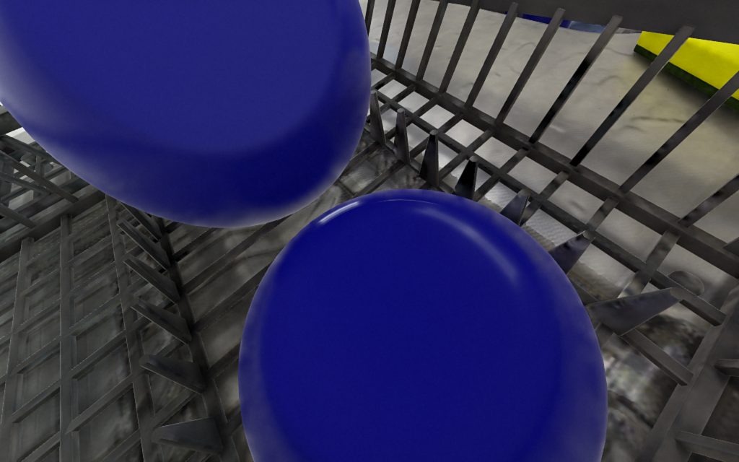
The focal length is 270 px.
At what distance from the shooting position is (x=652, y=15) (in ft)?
0.316

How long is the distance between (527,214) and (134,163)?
0.136 meters

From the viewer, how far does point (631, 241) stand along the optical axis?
0.141m

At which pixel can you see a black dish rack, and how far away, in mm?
[680, 421], 77 mm

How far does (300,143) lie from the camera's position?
0.216ft

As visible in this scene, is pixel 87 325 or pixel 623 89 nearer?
pixel 87 325

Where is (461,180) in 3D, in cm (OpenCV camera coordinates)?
(3.9, -2.2, 11.5)

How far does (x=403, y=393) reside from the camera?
0.045 metres

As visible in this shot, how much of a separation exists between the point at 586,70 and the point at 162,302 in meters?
0.217

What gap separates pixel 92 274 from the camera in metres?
0.172

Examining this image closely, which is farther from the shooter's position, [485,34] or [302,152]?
[485,34]

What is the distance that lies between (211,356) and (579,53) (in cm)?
35.8

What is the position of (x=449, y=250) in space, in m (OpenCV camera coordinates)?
(0.017, 0.004, 0.057)

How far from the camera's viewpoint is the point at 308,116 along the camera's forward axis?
0.063 m

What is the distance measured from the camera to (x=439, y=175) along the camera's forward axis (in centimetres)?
14.0

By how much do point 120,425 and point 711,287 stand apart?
265 mm

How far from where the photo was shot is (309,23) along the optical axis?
0.059 meters
